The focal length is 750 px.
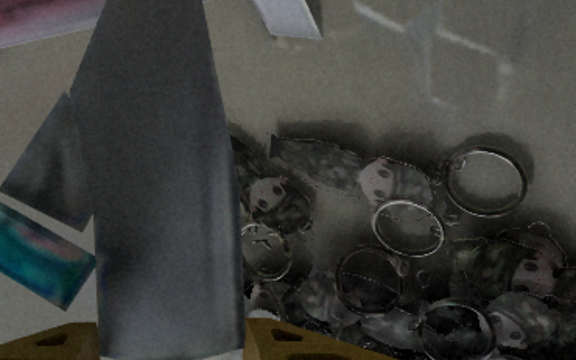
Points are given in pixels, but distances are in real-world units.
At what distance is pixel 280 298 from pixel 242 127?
0.071 meters

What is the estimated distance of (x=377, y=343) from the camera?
28.3 cm

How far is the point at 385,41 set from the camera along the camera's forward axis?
23.3cm

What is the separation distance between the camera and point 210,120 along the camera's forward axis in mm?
125

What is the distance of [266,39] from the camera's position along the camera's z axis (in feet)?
0.812

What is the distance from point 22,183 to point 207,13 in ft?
0.453

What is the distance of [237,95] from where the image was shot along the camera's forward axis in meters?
0.263

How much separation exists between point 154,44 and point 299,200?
15.9 cm

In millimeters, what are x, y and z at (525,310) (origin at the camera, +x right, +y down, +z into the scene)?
(74, 41, 250)

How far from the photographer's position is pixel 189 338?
14.7 cm

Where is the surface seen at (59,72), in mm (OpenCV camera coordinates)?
(-91, -43, 288)

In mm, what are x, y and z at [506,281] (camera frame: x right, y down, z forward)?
(69, 32, 250)

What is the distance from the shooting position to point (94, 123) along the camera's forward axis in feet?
0.401

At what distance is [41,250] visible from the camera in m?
0.131

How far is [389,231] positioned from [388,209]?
0.50 inches

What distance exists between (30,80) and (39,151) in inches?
7.35

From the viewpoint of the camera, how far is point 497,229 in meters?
0.252
